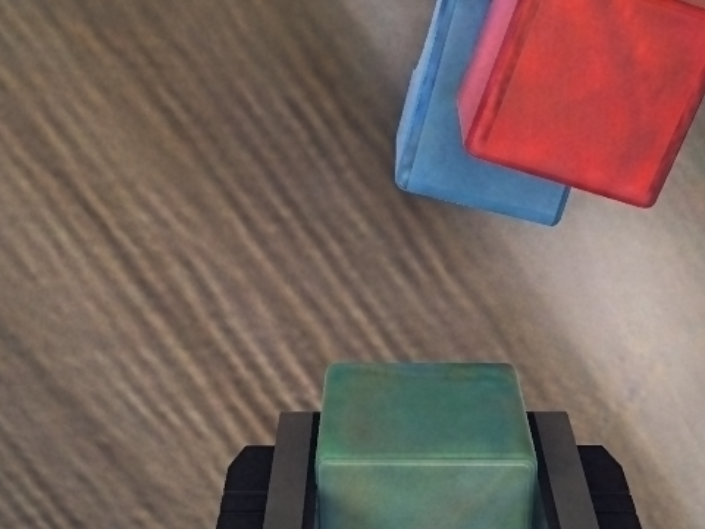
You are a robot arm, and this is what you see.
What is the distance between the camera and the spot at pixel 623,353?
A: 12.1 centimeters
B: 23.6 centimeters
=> B
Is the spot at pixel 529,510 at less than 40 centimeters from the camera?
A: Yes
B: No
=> A
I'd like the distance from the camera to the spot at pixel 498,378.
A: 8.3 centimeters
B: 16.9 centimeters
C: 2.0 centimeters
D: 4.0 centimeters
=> B
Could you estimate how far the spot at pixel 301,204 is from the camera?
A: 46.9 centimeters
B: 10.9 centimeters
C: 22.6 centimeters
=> C
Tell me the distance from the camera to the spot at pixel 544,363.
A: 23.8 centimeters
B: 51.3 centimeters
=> A
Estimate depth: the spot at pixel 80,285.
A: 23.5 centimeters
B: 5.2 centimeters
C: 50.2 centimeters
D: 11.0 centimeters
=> A
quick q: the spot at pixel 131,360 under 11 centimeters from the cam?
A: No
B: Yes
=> A
